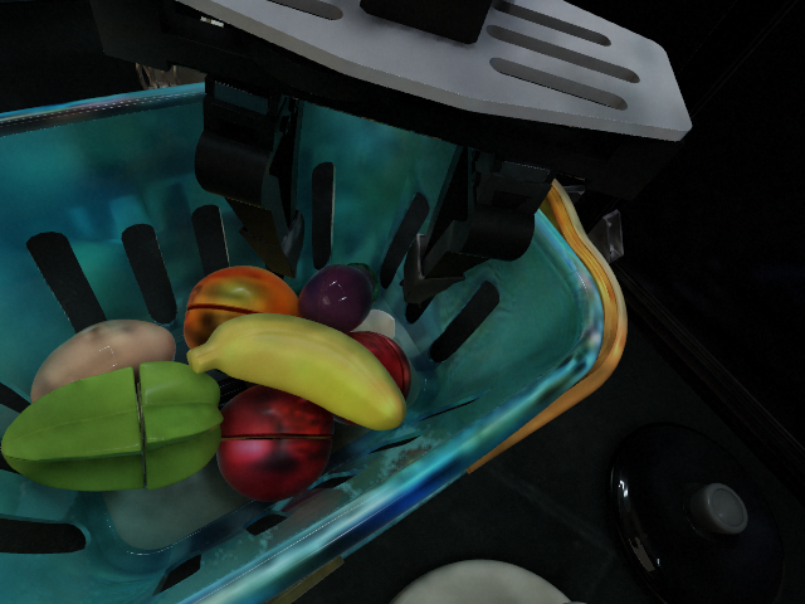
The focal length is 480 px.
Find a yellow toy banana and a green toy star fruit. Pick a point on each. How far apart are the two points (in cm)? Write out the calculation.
Yellow toy banana: pixel (345, 390), depth ≈ 20.2 cm
Green toy star fruit: pixel (175, 390), depth ≈ 19.8 cm
Offset across the image ≈ 7.0 cm
Depth offset = 20.2 - 19.8 = 0.4 cm
Distance = √(offset across the image² + depth offset²) = √(7.0² + 0.4²) = 7.0 cm
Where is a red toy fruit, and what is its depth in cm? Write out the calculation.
Pixel: (284, 477)
Edge pixels: (218, 469), (324, 469)
Apparent span = 324 - 218 = 106 px
True span ≈ 4.6 cm
Distance from the camera = focal length · true span / apparent span = 480 · 4.6 / 106 = 20.8 cm
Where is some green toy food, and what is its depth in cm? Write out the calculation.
Pixel: (97, 442)
Edge pixels: (67, 384), (73, 490)
Apparent span = √((73 - 67)² + (490 - 384)²) = 106 px
True span ≈ 4.2 cm
Distance from the camera = focal length · true span / apparent span = 480 · 4.2 / 106 = 19.0 cm
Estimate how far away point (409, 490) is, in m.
0.133
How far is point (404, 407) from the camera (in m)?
0.206
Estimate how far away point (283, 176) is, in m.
0.179
